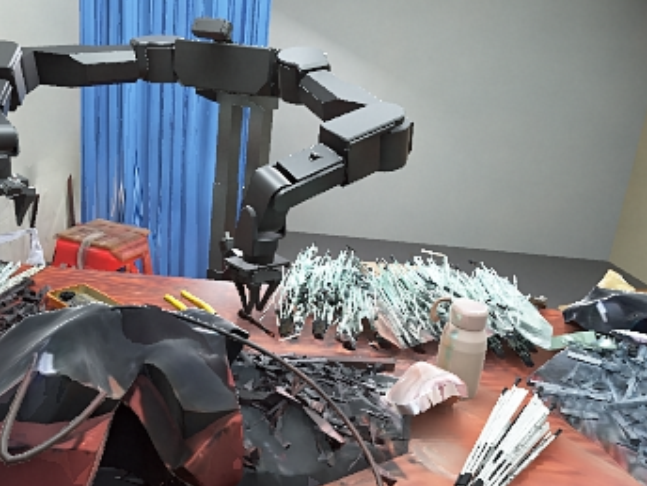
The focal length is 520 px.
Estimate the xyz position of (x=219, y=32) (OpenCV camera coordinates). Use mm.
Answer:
(-240, -484, 1167)

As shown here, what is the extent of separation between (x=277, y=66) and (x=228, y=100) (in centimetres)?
24.5

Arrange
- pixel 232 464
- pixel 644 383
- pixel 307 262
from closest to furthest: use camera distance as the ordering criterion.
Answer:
pixel 232 464
pixel 644 383
pixel 307 262

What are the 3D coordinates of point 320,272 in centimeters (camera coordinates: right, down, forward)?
(-0.6, 6.0, 114.9)

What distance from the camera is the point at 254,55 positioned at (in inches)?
48.26

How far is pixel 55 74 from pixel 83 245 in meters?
0.861

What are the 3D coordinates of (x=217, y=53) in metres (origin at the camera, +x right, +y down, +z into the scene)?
(-0.261, -0.467, 1.254)

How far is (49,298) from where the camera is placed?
0.955 meters

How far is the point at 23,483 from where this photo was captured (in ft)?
1.496

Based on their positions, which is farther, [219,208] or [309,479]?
[219,208]

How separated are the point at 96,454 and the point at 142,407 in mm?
72

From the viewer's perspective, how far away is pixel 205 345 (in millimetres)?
633

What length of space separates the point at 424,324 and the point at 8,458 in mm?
698

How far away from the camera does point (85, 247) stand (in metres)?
1.970

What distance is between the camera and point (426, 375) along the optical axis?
2.427ft

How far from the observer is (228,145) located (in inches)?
57.15

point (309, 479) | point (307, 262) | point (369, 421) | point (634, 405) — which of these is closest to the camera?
point (309, 479)

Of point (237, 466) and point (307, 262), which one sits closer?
point (237, 466)

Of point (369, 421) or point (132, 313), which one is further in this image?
point (369, 421)

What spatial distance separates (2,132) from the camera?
3.191ft

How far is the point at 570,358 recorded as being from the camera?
0.909m

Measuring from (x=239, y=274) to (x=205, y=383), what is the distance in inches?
13.64
